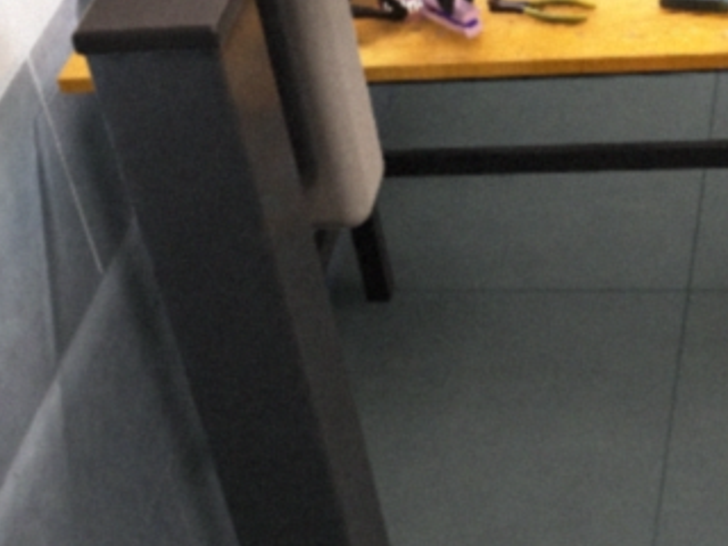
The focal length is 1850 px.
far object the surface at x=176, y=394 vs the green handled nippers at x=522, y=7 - the surface at x=176, y=394
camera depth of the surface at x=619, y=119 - 3.28 metres
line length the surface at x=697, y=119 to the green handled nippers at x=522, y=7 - 1.41 metres
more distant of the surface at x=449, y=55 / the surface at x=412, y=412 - the surface at x=412, y=412
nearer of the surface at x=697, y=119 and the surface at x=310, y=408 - the surface at x=310, y=408
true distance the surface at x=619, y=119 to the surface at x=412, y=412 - 0.79 metres
